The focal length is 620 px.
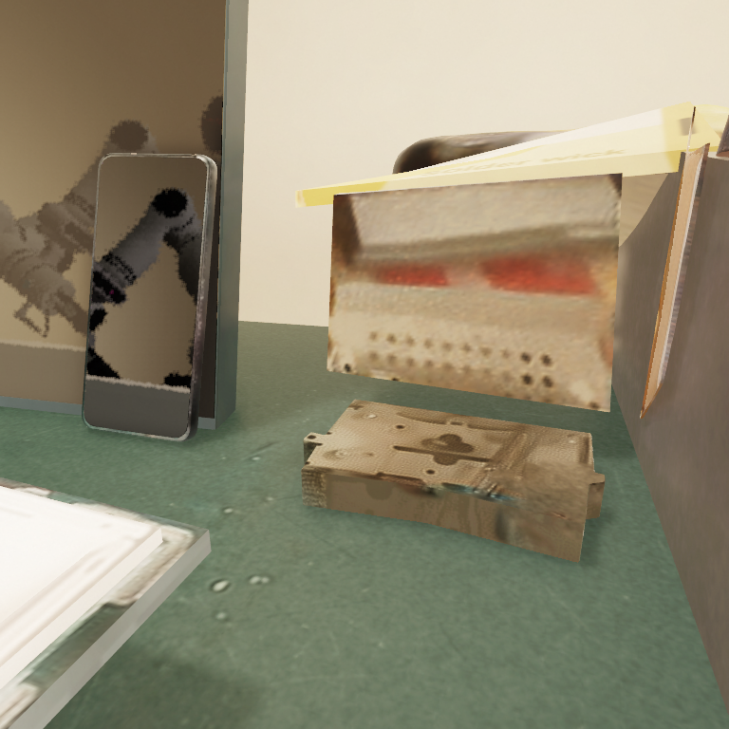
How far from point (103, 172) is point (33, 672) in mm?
291

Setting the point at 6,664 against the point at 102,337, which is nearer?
the point at 6,664

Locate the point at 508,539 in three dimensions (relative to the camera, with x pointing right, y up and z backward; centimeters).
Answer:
(6.1, -7.4, -26.3)

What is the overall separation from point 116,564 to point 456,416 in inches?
8.28

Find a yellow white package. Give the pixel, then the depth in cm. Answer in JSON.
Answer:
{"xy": [662, 148], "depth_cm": 30.7}

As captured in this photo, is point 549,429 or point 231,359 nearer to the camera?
point 549,429

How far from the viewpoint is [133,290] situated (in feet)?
1.153

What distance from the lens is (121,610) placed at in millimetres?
154

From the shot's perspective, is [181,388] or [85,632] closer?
[85,632]

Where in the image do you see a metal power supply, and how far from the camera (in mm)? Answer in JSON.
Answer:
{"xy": [442, 475], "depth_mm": 281}

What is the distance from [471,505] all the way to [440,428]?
0.212ft

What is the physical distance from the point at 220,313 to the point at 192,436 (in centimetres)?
7.2

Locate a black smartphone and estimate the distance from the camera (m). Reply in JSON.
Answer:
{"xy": [138, 252], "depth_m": 0.350}

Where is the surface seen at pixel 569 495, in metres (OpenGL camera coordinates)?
(0.087, -0.056, -0.265)

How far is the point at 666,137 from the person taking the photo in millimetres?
318

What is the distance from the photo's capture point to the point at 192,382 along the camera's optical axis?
34.4 centimetres

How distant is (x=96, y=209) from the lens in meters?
0.357

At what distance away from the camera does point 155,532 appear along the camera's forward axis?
0.577 feet

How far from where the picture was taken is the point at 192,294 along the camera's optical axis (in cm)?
34.2

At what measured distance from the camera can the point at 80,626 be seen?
0.489ft
